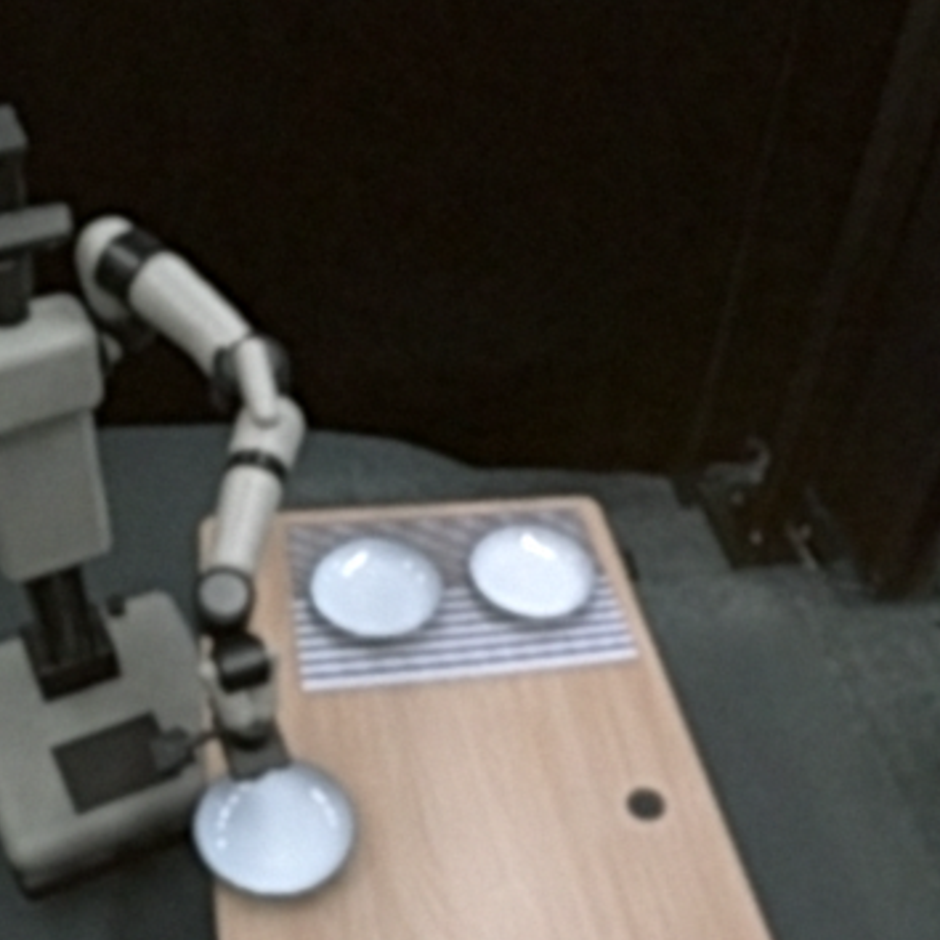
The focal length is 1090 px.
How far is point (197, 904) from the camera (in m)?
1.678
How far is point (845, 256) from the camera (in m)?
2.284
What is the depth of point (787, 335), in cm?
265.1
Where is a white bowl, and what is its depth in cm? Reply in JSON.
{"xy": [553, 574], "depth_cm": 153.1}
